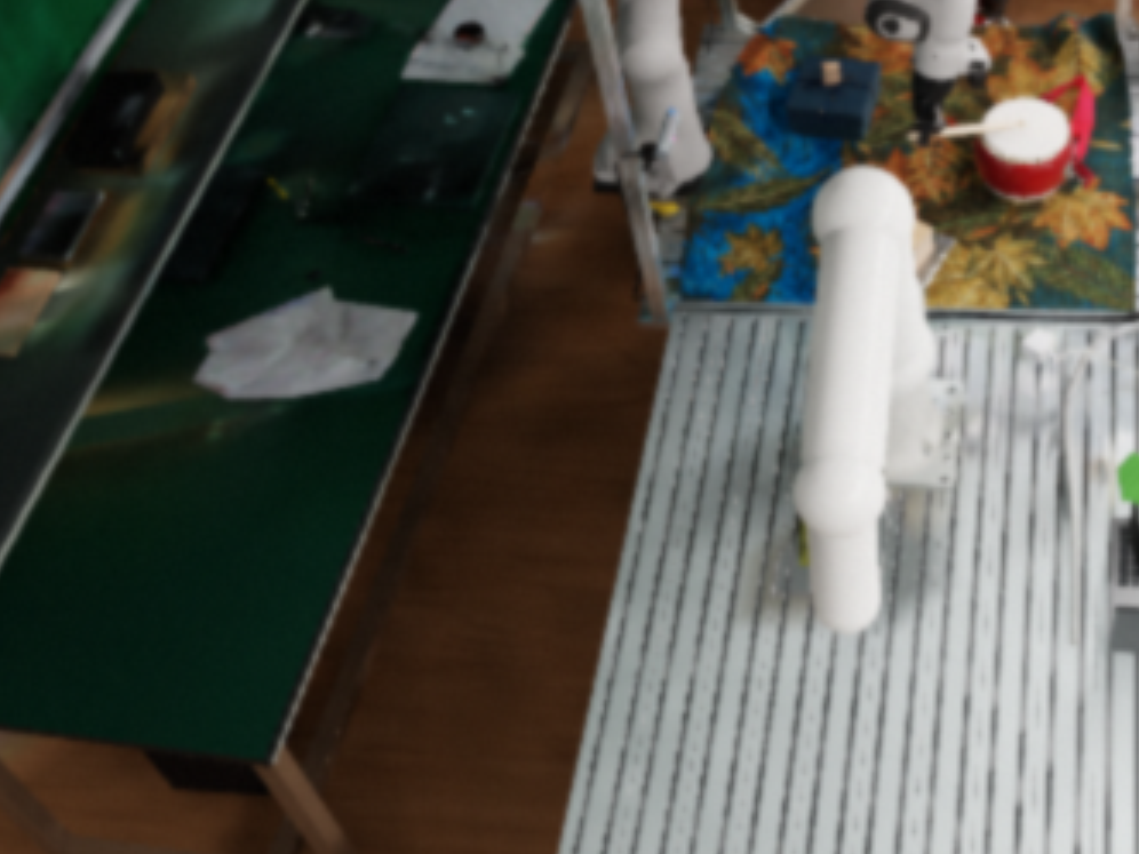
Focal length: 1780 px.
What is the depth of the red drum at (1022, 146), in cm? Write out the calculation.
True span ≈ 19.2 cm
Endpoints: (1005, 100), (1042, 197)
Span in the image = √((1042 - 1005)² + (197 - 100)²) = 104 px
Distance = focal length · true span / span in the image = 1780 · 19.2 / 104 = 328.6 cm
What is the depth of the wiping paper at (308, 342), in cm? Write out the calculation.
True span ≈ 37.0 cm
Endpoints: (206, 362), (411, 323)
Span in the image = √((411 - 206)² + (362 - 323)²) = 209 px
Distance = focal length · true span / span in the image = 1780 · 37.0 / 209 = 315.1 cm
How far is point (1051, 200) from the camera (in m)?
3.24
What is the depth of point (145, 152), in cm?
305.4
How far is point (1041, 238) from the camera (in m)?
3.19
